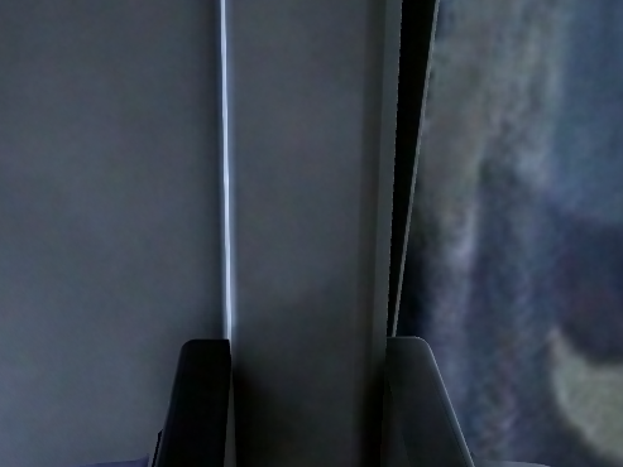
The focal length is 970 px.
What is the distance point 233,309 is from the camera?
10.8 centimetres

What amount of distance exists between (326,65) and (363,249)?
19 mm

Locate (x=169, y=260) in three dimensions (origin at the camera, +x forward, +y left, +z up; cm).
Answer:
(12.4, 1.8, -0.3)

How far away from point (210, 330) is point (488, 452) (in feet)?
0.44

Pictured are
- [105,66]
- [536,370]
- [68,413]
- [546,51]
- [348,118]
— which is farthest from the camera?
[536,370]

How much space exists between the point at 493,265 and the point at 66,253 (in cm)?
11.9

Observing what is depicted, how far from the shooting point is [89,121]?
0.12 m

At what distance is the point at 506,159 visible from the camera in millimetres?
220

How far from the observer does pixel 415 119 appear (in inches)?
4.95

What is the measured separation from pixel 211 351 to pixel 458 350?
4.89 inches

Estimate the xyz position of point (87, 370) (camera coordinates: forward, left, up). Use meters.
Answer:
(0.137, 0.032, -0.019)

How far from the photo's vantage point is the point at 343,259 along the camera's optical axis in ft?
0.33

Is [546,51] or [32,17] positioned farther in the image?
[546,51]

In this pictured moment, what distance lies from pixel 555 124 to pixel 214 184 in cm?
12.3

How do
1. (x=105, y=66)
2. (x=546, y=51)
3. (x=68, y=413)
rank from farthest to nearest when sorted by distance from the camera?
(x=546, y=51) → (x=68, y=413) → (x=105, y=66)

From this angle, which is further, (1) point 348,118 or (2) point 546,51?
(2) point 546,51

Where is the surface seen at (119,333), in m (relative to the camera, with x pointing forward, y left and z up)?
(0.132, 0.026, -0.014)

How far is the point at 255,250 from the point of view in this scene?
0.342 ft

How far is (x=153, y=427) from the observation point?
135 millimetres

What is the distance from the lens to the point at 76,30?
11.8 centimetres

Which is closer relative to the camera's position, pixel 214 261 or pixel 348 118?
pixel 348 118

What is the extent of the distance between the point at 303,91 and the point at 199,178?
1.07 inches

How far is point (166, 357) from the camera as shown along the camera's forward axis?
13.0cm
